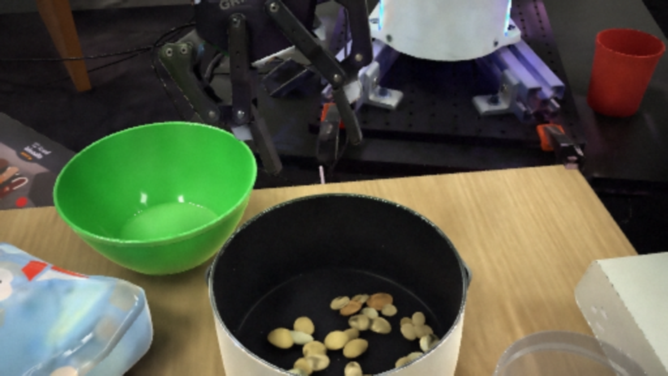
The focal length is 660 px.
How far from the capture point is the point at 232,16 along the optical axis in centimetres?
41.2

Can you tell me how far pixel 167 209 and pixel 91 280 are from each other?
15.5cm

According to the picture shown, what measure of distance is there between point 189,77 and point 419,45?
0.38 metres

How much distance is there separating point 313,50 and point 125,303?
20.3 cm

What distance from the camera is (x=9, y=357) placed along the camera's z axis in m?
0.40

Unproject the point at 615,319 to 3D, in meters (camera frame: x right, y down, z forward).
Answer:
(0.189, 0.088, 0.447)

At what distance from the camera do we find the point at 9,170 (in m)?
0.90

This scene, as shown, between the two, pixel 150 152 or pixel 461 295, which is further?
pixel 150 152

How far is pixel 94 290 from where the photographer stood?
1.428ft

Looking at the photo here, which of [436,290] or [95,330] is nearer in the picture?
[95,330]

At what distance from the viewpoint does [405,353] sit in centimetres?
46.5

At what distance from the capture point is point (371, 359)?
462mm

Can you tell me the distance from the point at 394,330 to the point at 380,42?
422mm

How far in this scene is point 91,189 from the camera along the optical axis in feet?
1.83

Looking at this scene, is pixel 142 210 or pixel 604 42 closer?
pixel 142 210

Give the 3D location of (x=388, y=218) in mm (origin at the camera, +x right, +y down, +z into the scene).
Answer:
(40, 22, 486)

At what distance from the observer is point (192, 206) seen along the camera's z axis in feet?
1.96

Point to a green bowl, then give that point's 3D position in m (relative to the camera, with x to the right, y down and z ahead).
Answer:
[136, 223], at (-0.172, 0.031, 0.578)

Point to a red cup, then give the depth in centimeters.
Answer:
(625, 50), 78.6 centimeters
